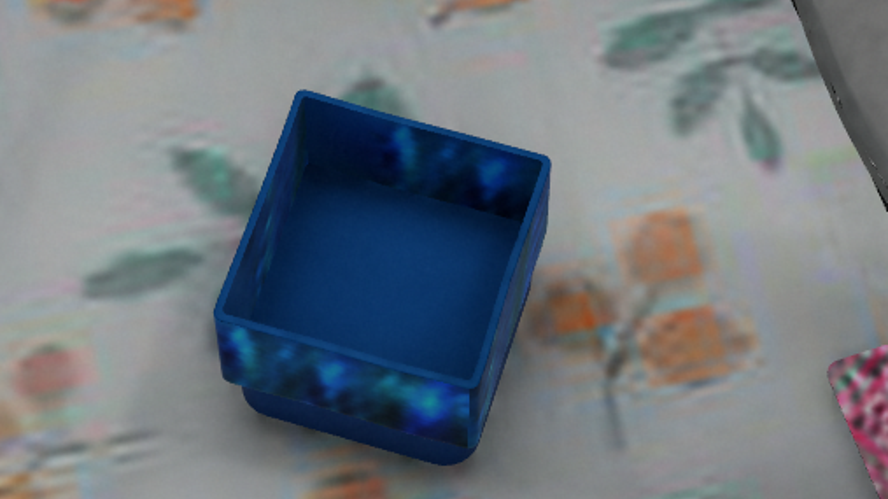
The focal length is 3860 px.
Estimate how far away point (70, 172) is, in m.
0.943
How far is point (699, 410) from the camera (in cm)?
91.0
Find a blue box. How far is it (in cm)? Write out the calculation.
Pixel: (331, 338)
Opposite edges: (332, 435), (423, 122)
Span in the image = sqrt((423 - 332)^2 + (435 - 122)^2) = 326 px
True span ≈ 7.8 cm
Distance from the camera = focal length * true span / span in the image = 3860 * 7.8 / 326 = 92.4 cm
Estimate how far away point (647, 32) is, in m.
0.956
